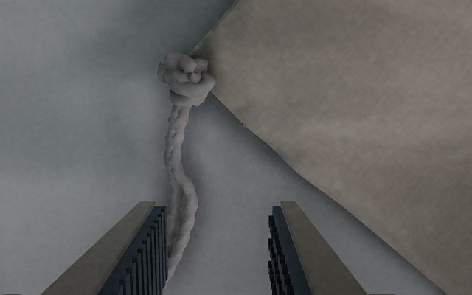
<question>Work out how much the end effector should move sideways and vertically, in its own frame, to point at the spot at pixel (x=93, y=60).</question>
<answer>Move 48 mm left and 48 mm up.</answer>
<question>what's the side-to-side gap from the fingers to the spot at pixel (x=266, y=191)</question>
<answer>Best guess: 16 mm right.</answer>
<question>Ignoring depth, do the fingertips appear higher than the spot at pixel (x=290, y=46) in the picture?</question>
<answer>No.</answer>
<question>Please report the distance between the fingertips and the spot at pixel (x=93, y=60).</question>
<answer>roughly 90 mm</answer>
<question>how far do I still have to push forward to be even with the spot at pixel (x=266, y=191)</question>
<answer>44 mm forward.</answer>
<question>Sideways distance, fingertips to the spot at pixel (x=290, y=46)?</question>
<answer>About 20 mm right, I think.</answer>
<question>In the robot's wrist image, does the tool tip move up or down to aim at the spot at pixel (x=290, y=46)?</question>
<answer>Looks like up.</answer>
